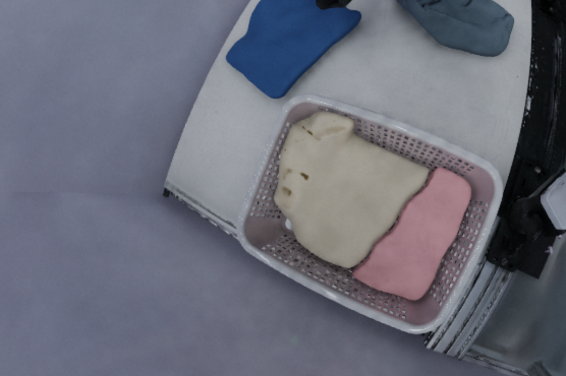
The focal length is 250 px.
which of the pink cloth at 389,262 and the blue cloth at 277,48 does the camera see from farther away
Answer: the blue cloth
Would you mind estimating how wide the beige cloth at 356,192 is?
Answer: 0.212m
